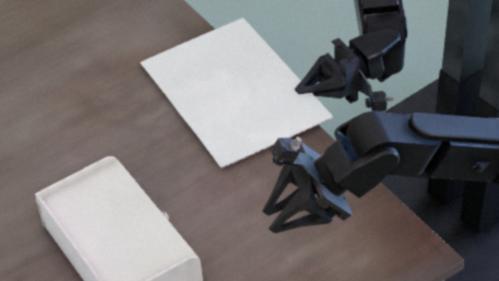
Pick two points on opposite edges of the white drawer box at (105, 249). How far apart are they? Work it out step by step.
Real span: about 15.3 cm
Endpoints: (76, 270), (159, 211)
Span in pixels = sqrt((159 - 76)^2 + (270 - 211)^2) = 102 px
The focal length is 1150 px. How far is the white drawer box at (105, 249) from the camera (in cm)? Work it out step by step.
Distance from the camera = focal length * real span / span in pixels = 1150 * 15.3 / 102 = 172.5 cm
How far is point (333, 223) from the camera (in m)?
1.75
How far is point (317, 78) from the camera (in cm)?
196.4
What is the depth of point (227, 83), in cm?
197.2
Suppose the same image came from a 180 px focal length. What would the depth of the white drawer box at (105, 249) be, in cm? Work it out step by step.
Distance from the camera = focal length * real span / span in pixels = 180 * 15.3 / 102 = 27.0 cm
